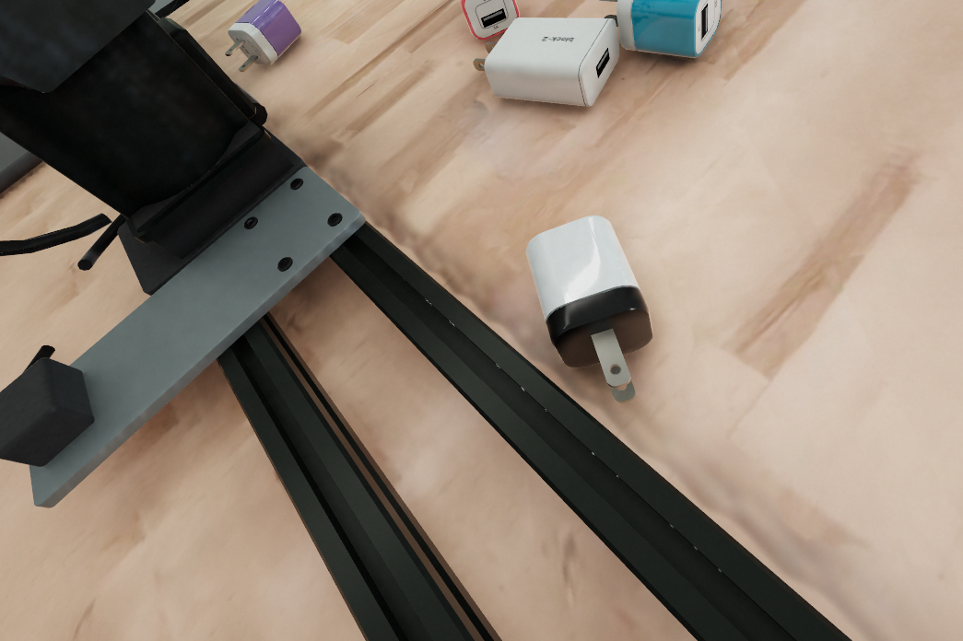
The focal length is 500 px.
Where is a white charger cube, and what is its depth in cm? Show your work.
Position in the image: (577, 282)
Endpoints: (563, 224), (627, 401)
Size in the image = sqrt((627 - 563)^2 + (401 - 224)^2) = 188 px
Actual size ≈ 5.4 cm
Distance = focal length * actual size / size in the image = 500 * 5.4 / 188 = 14.4 cm
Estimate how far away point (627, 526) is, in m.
0.112
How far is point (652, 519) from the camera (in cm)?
11.5
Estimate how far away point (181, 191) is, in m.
0.199
